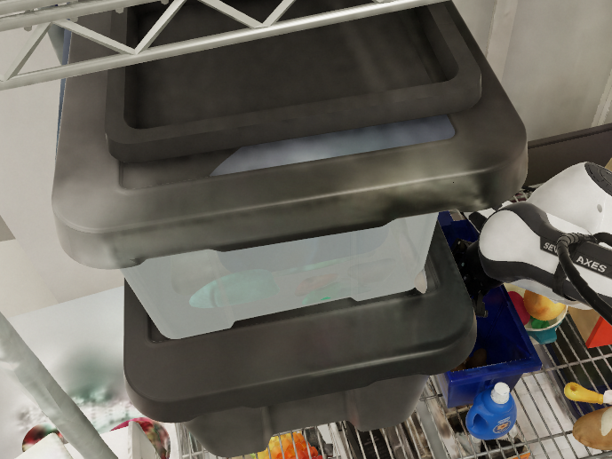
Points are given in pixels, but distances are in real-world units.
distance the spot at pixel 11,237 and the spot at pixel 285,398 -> 189.7 cm
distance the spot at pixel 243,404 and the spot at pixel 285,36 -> 41.8 cm
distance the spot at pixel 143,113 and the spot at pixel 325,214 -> 21.0 cm
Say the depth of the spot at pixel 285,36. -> 66.3 cm
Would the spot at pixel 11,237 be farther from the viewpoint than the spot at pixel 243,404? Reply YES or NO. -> YES
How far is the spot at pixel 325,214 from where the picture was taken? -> 52.6 cm
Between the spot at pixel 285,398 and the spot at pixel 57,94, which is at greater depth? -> The spot at pixel 57,94
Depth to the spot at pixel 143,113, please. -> 59.6 cm
